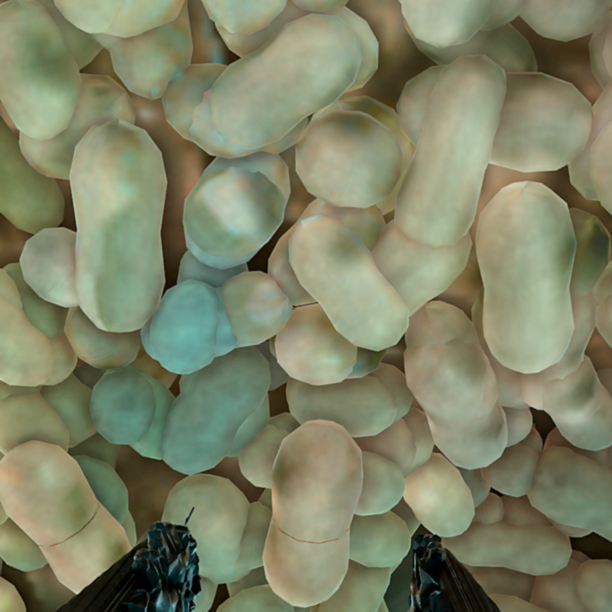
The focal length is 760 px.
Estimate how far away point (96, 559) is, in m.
0.126
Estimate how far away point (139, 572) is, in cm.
8.0
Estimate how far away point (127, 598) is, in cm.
7.7
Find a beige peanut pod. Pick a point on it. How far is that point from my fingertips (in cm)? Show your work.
Where the fingertips would meet: pixel (302, 570), depth ≈ 10.3 cm
Beige peanut pod: pixel (326, 498), depth ≈ 11.6 cm
Ahead = object depth − fingertip depth = 11.6 − 10.3 = 1.3 cm
Right of the fingertips ≈ 0.3 cm
Down from the fingertips ≈ -0.7 cm
Straight-line distance = √(ahead² + right² + down²) = √(1.3² + 0.3² + (-0.7)²) = 1.5 cm
